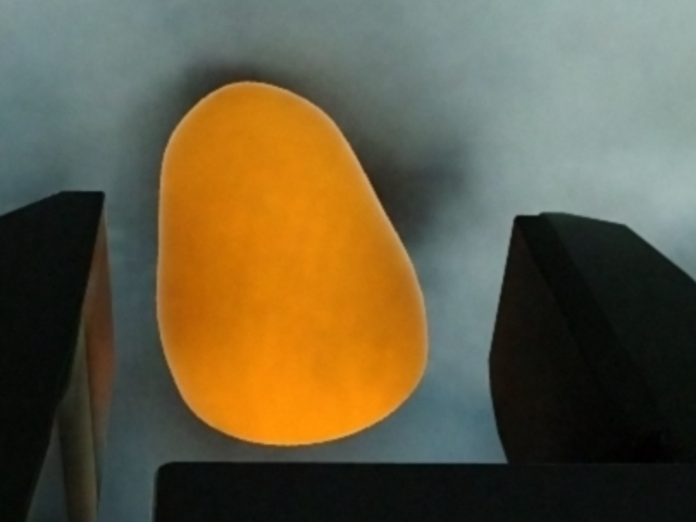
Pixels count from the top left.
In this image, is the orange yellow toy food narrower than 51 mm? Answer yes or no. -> Yes
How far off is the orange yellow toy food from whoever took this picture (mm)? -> The orange yellow toy food sits about 116 mm away.
